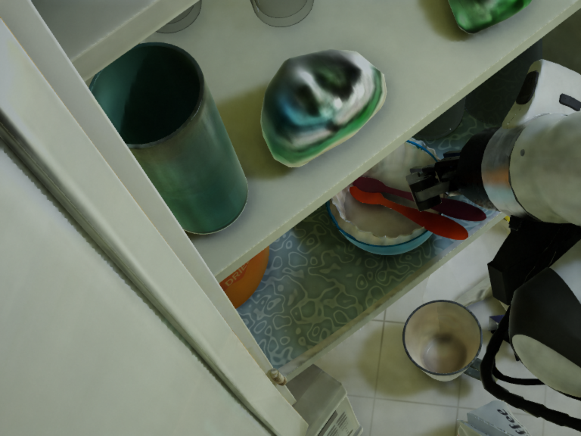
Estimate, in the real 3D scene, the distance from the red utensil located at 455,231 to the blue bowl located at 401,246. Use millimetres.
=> 56 millimetres
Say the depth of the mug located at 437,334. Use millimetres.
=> 1340 millimetres
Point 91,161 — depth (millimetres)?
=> 443 millimetres
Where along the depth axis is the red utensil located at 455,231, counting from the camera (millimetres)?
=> 953 millimetres
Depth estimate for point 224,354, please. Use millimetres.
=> 689 millimetres
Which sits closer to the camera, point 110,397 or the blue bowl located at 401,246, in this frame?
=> point 110,397
